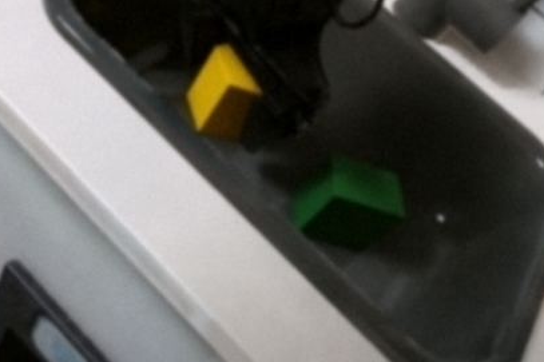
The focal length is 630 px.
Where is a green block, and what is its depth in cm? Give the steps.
Location: (373, 209)
Edges: (298, 188), (399, 222)
Apparent size = sqrt((399 - 298)^2 + (222 - 188)^2) = 107 px
Real size ≈ 5.2 cm
Depth = focal length * real size / apparent size = 630 * 5.2 / 107 = 30.6 cm
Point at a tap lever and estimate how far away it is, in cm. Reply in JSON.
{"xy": [519, 7], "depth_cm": 32.9}
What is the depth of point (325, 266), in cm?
22.2
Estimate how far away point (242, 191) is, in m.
0.228
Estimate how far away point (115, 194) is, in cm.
21.3
